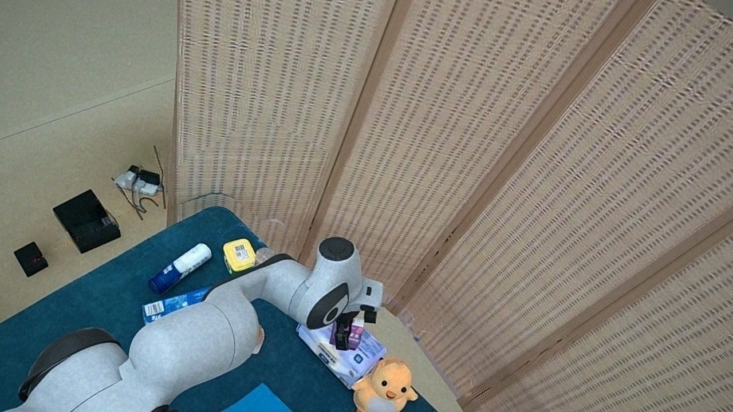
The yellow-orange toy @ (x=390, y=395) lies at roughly 1.040 m from the camera.
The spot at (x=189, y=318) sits 0.636 m from the camera.
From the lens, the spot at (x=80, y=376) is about 0.581 m away.
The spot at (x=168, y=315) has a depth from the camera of 0.644 m.
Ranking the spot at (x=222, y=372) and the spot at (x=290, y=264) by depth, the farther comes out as the spot at (x=290, y=264).
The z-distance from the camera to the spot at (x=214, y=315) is 0.661 m.
